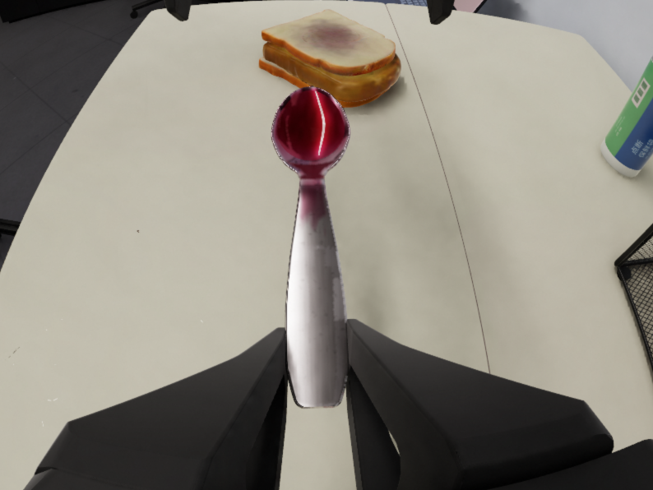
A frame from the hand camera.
Query: Tell me the sideways offset of the wire rack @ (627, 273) relative to the end effector. In cm, please. Positive means right.
Result: +28.3
Query: how far ahead of the gripper tips is the wire rack along its axis
In cm, please.
Result: 15.1
